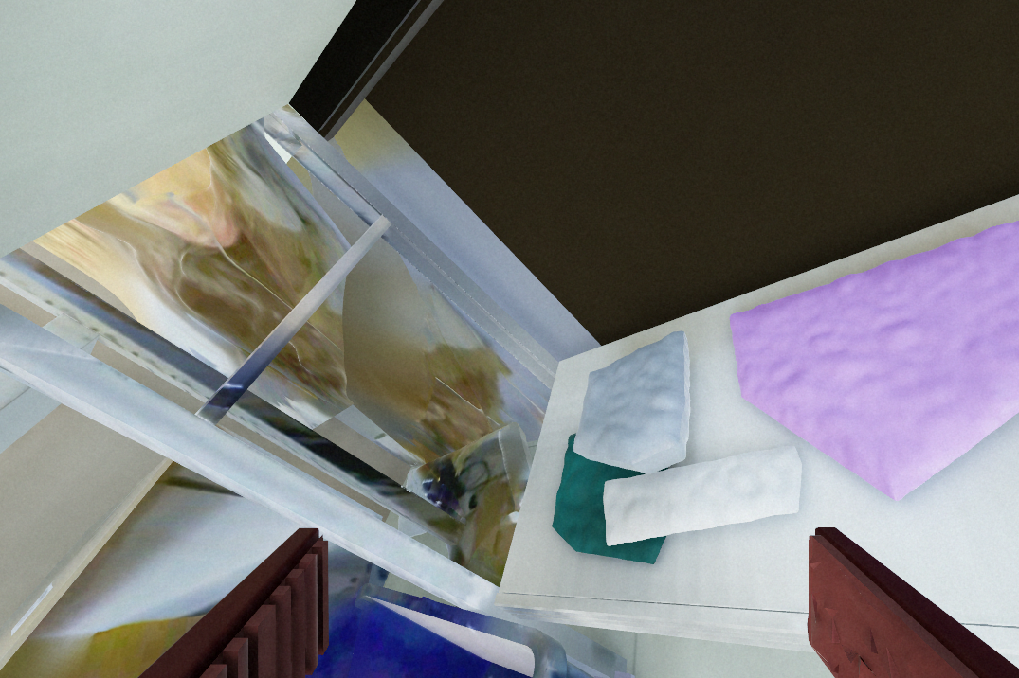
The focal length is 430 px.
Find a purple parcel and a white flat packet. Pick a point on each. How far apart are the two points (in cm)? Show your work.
Purple parcel: pixel (996, 300), depth ≈ 36.7 cm
White flat packet: pixel (729, 500), depth ≈ 40.3 cm
Gap across the image ≈ 28.5 cm
Depth gap = 40.3 - 36.7 = 3.6 cm
Straight-line distance = sqrt(gap across the image^2 + depth gap^2) = sqrt(28.5^2 + 3.6^2) = 28.7 cm
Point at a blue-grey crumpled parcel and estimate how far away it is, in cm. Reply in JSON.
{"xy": [656, 397], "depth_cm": 48.2}
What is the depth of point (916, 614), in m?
0.061
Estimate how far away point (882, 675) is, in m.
0.064
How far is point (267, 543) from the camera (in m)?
0.645
